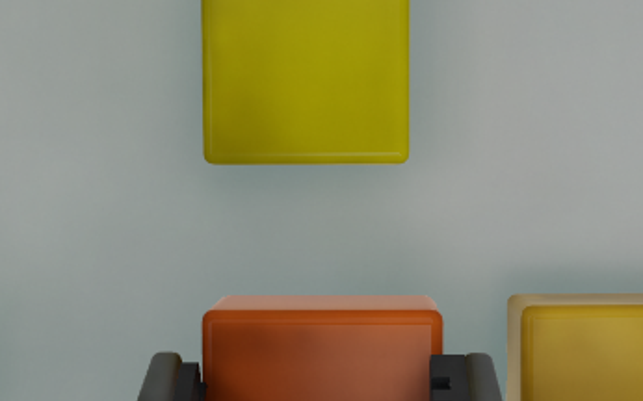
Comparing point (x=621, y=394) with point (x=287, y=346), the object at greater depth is point (x=621, y=394).
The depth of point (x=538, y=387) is 14.4 cm.
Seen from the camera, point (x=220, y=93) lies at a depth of 14.5 cm.
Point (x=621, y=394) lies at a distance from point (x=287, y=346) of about 5.2 cm.
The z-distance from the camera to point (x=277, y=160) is 14.5 cm.
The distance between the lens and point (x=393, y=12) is 14.4 cm.
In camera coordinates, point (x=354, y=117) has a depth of 14.4 cm.
